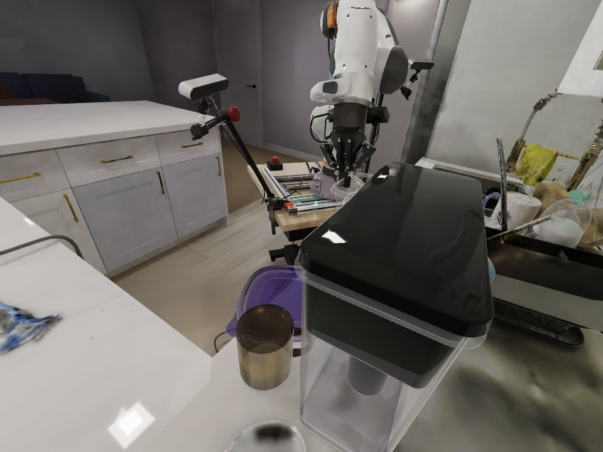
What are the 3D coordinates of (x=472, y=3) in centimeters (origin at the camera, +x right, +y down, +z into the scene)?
(73.3, -94.2, 104.9)

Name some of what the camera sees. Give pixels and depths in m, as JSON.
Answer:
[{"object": "dish rack", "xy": [514, 289], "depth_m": 0.396}, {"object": "amber cup", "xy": [258, 325], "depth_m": 0.337}, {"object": "faucet", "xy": [588, 157], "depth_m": 0.734}, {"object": "black lid", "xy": [414, 242], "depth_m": 0.198}]

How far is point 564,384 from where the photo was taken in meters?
0.360

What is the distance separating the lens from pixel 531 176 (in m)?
0.848

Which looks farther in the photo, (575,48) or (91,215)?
(91,215)

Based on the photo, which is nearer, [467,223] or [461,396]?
[467,223]

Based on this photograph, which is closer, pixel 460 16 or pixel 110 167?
pixel 460 16

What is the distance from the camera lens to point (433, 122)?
1.342m

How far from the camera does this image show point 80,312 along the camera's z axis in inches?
17.93

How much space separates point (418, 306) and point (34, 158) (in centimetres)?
169.6

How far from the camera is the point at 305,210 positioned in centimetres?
117.4

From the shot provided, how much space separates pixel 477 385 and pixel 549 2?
55.36 inches

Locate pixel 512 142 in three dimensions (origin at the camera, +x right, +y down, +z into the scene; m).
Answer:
(1.000, -0.391, 1.146)

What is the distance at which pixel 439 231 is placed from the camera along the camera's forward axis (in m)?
0.218

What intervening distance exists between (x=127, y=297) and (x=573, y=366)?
2.455ft

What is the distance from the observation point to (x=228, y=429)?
31.6 centimetres

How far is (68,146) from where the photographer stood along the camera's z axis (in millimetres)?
1360

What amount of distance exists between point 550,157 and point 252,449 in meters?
1.136
